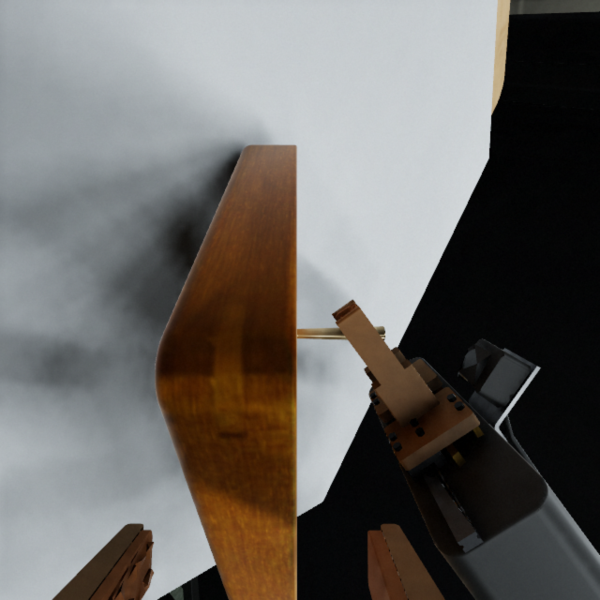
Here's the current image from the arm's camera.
extra depth of the point at (x=202, y=52) over the point at (x=148, y=558) (cm) ... 3.7
estimated 3D distance, the point at (x=148, y=558) to the point at (x=519, y=25) (cm) ... 159.3
depth to the point at (x=519, y=25) (cm) ... 115.9
the point at (x=362, y=26) or the point at (x=15, y=100) farther away ... point at (x=362, y=26)
which farther the point at (x=342, y=597) or the point at (x=396, y=256) ... point at (x=342, y=597)
estimated 3D distance, the point at (x=202, y=52) to the point at (x=342, y=597) (cm) ... 137.7
point-to-point distance the point at (x=362, y=26)–the point at (x=396, y=256) (cm) ... 19.6
